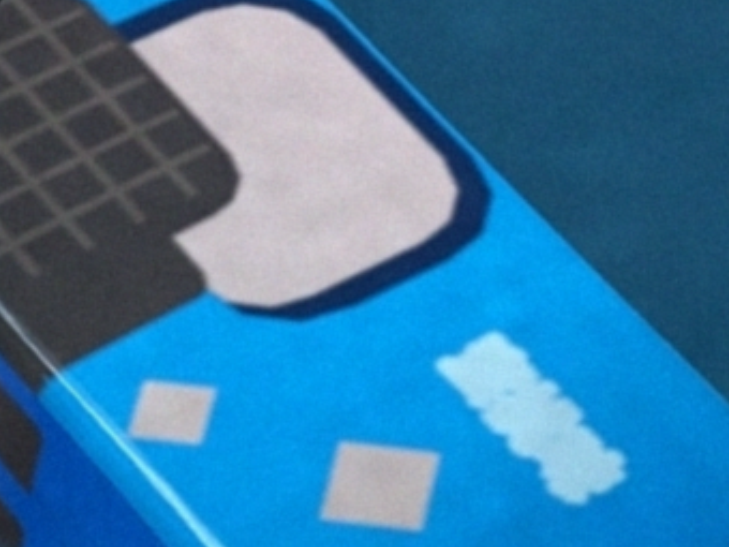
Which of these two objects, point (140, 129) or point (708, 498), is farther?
point (140, 129)

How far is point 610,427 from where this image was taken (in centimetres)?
36.3

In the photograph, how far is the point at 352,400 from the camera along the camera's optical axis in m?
0.363

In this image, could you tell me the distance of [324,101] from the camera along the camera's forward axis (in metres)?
0.387

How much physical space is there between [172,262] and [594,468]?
42 millimetres

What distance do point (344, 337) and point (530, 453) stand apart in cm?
2.0

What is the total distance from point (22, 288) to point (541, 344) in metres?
0.046

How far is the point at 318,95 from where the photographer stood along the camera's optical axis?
1.271ft

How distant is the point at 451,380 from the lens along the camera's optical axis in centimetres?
36.5

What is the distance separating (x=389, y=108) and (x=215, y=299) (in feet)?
0.095

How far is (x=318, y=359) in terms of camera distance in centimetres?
36.6

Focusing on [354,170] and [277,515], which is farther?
[354,170]

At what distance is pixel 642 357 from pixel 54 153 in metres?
0.056

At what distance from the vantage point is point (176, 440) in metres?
0.360

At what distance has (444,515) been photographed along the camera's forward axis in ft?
1.166

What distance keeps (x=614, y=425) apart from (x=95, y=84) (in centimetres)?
5.9

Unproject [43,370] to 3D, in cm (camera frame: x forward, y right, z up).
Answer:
(36.5, -2.8, -0.8)

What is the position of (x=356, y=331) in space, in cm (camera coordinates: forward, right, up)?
(36.8, -0.1, -0.5)

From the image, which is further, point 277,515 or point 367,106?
point 367,106

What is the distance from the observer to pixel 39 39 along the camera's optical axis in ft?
1.278

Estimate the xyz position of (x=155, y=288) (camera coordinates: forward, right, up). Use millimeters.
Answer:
(370, -18, -1)
